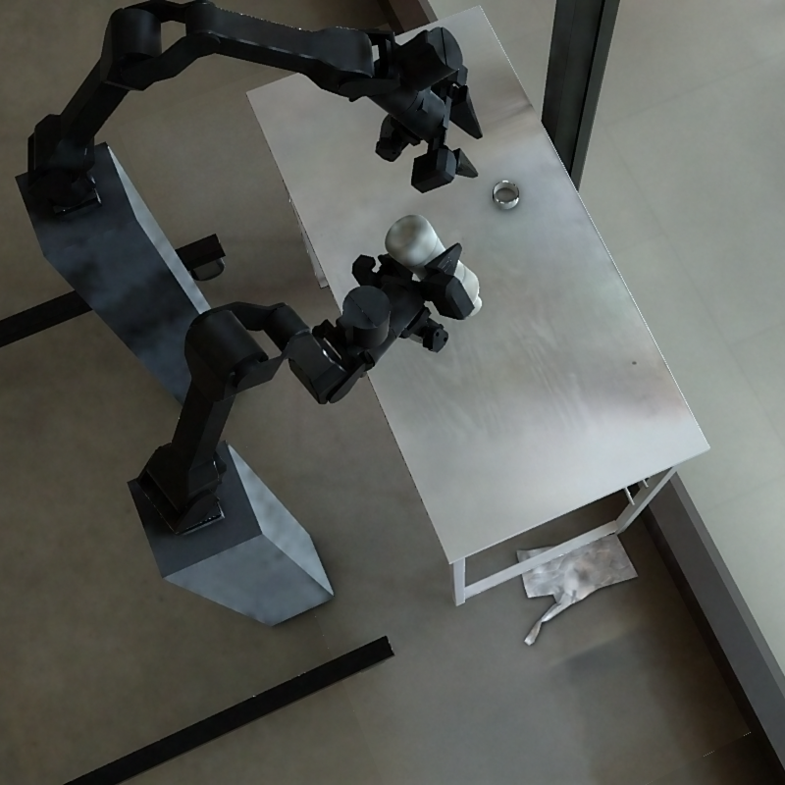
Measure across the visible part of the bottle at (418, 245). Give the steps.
Actual size ~ 6.9 cm
Endpoints: (392, 224), (433, 258)
Size in the image = sqrt((433 - 392)**2 + (258 - 224)**2) = 53 px
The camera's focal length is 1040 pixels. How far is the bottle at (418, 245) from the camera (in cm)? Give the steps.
Depth = focal length * actual size / size in the image = 1040 * 6.9 / 53 = 135.4 cm
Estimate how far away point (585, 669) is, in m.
2.080
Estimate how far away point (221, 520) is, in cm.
137.2
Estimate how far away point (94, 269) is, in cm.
157.3
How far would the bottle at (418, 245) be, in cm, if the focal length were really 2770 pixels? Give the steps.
Depth = focal length * actual size / size in the image = 2770 * 6.9 / 53 = 360.6 cm
